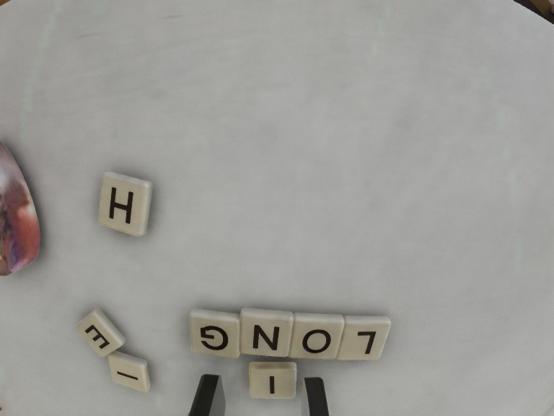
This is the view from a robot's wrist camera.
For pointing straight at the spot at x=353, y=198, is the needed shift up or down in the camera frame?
Per the wrist feed, pointing the jaws at the spot at x=353, y=198 needs a move up.
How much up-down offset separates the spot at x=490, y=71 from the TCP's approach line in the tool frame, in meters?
The up/down offset of the spot at x=490, y=71 from the tool axis, in the end effector's frame, is 0.128 m up.
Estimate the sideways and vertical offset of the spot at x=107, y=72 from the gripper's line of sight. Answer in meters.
Depth aside, aligning with the spot at x=107, y=72 needs a move of 0.056 m to the left and 0.124 m up.
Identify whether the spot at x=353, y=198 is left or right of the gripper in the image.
Relative to my fingers, the spot at x=353, y=198 is on my right.
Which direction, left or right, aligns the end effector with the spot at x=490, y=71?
To grasp the spot at x=490, y=71, the jaws have to slide right.
